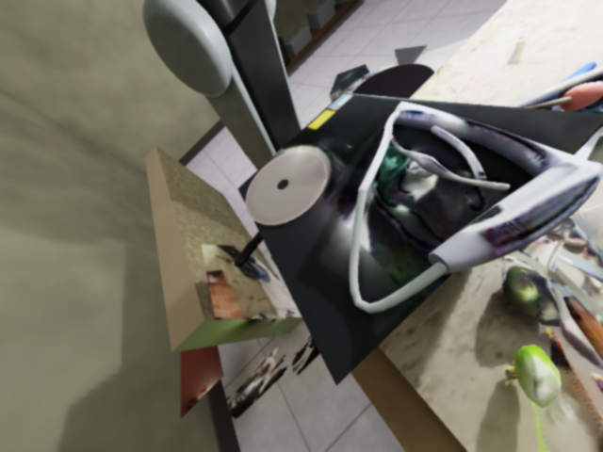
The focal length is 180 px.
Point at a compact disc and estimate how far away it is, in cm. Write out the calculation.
Pixel: (264, 201)
Endpoints: (253, 220), (318, 155)
Span in pixels = sqrt((318 - 253)**2 + (220 - 155)**2) = 92 px
Real span ~ 10.2 cm
Depth = focal length * real span / span in pixels = 180 * 10.2 / 92 = 20.0 cm
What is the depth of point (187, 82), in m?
0.361
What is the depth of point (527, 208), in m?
0.089
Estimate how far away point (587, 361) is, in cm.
14.9
